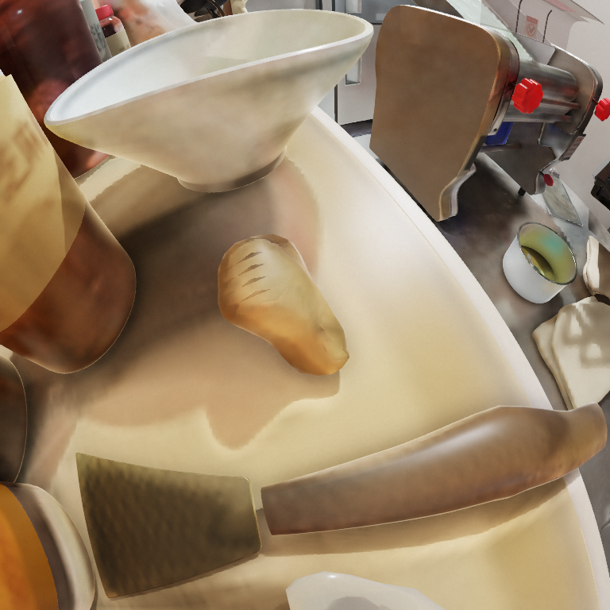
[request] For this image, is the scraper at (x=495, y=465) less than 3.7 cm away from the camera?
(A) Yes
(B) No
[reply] (B) No
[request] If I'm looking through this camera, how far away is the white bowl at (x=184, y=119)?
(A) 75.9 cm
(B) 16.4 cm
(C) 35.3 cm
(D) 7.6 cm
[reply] (D) 7.6 cm
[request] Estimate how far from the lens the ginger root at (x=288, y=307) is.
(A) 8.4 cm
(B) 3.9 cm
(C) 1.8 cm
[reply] (A) 8.4 cm
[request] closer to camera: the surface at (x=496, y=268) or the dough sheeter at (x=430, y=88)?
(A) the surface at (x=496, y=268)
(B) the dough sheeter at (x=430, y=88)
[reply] (B) the dough sheeter at (x=430, y=88)
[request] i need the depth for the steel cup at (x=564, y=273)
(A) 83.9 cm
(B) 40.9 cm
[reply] (B) 40.9 cm
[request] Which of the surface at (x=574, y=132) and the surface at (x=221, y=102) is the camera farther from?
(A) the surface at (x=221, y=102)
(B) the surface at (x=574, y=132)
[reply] (B) the surface at (x=574, y=132)
